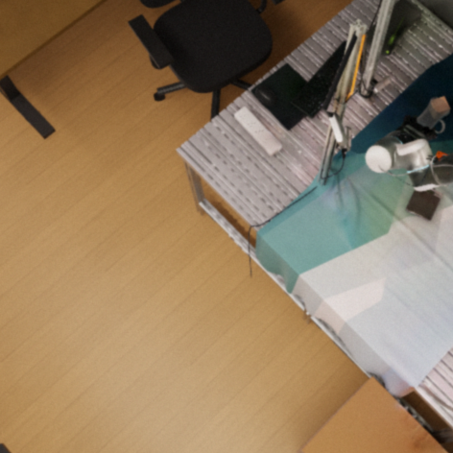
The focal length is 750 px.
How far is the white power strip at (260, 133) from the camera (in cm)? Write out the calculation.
True size ≈ 23.2 cm
Edge pixels: (238, 110), (277, 151)
Size in pixels = √((277 - 238)² + (151 - 110)²) = 57 px
Depth = focal length · true size / size in pixels = 750 · 23.2 / 57 = 305.3 cm
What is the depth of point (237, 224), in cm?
360.4
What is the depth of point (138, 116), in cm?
378.0
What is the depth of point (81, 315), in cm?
342.8
